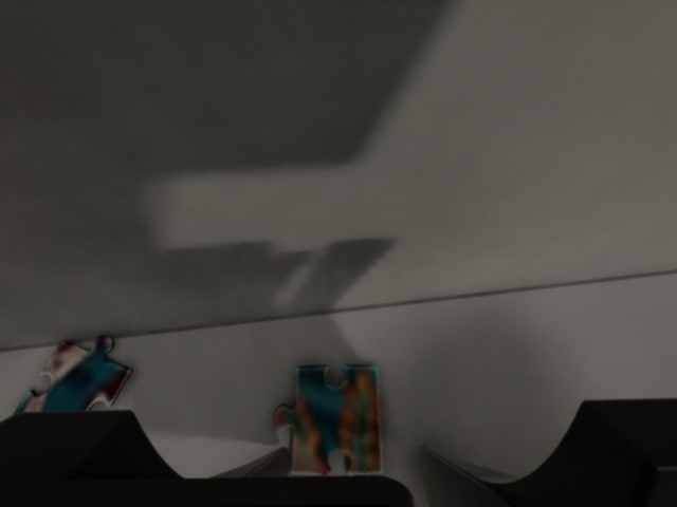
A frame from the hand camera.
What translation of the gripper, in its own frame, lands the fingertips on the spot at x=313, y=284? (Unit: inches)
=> Left by 0.7 inches, up by 2.9 inches and forward by 0.8 inches
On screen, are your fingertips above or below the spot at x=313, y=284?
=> Below
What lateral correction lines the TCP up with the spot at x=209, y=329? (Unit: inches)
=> Left by 3.1 inches
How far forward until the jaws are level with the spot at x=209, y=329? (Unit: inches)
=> Around 1.9 inches
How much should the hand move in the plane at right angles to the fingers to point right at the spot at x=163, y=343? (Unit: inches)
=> Left by 4.1 inches and up by 1.1 inches
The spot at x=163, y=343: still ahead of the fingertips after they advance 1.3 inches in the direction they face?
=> Yes
